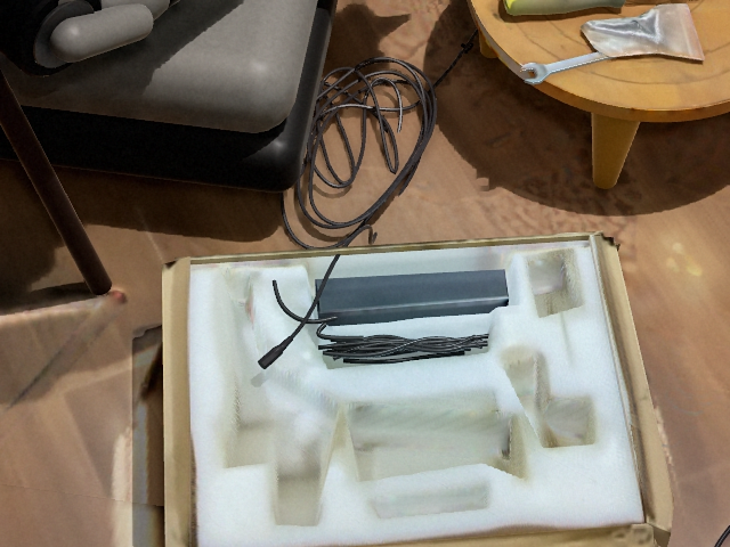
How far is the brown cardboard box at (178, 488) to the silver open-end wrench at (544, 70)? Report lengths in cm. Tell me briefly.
Somewhere around 52 cm.

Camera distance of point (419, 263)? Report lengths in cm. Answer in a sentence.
The depth is 177 cm.

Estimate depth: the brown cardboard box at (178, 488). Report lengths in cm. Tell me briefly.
161 cm or so.

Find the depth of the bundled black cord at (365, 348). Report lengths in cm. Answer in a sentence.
I'd estimate 173 cm.

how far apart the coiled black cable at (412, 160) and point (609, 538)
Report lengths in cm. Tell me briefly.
Close to 48 cm.

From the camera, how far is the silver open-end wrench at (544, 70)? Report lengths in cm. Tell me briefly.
182 cm from the camera.

